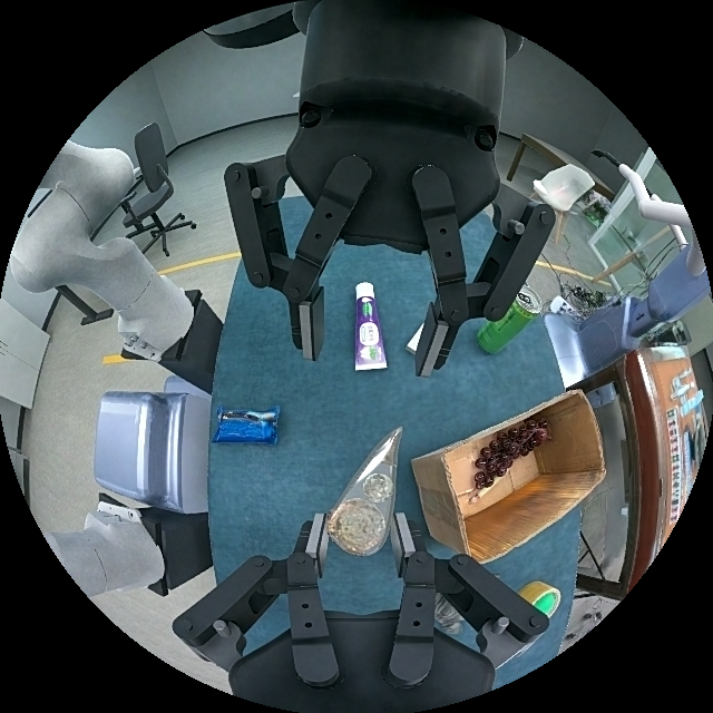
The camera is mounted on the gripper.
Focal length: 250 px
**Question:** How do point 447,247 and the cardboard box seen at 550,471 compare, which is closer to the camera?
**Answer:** Point 447,247.

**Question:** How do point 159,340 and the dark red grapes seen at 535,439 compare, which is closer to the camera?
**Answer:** The dark red grapes seen at 535,439.

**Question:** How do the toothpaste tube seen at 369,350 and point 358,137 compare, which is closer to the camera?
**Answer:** Point 358,137.

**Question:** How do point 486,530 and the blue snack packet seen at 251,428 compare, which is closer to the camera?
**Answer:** Point 486,530.

